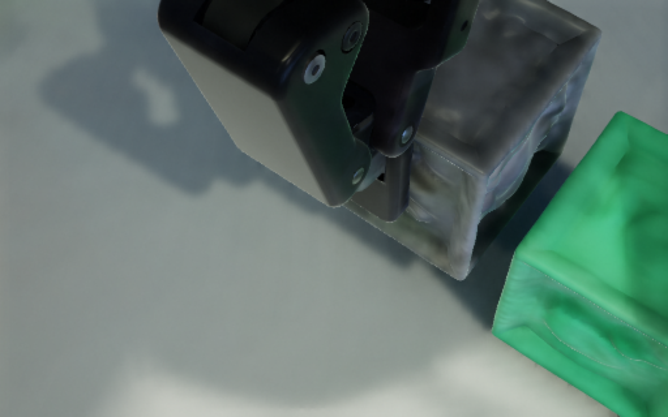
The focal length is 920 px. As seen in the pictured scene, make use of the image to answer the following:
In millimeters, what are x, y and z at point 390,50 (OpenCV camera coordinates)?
(11, -32, 183)

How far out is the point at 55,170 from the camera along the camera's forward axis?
305 millimetres

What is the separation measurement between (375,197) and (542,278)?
0.157 feet

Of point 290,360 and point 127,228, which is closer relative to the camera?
point 290,360

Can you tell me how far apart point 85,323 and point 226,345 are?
1.72 inches

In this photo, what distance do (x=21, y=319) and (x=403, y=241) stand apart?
119 mm

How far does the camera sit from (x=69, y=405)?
0.264m

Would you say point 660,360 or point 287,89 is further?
point 660,360

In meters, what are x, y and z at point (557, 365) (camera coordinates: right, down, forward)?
(0.063, 0.044, 0.259)

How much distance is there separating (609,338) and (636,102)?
108 mm

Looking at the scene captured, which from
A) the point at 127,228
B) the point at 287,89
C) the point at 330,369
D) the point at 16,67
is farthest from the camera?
the point at 16,67

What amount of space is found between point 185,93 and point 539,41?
5.46 inches

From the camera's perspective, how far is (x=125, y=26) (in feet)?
1.101

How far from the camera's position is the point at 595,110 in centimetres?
31.0

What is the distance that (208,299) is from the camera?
279 mm

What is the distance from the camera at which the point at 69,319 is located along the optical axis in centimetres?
27.7

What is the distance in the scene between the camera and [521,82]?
0.220 meters

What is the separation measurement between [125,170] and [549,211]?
14.4 centimetres

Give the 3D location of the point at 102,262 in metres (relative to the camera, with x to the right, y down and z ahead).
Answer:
(-0.072, 0.017, 0.287)

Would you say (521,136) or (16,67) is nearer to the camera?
(521,136)

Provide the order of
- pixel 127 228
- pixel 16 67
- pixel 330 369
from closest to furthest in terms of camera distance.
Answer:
pixel 330 369 < pixel 127 228 < pixel 16 67

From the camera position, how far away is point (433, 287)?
279 millimetres

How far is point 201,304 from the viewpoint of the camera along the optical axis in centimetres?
27.8
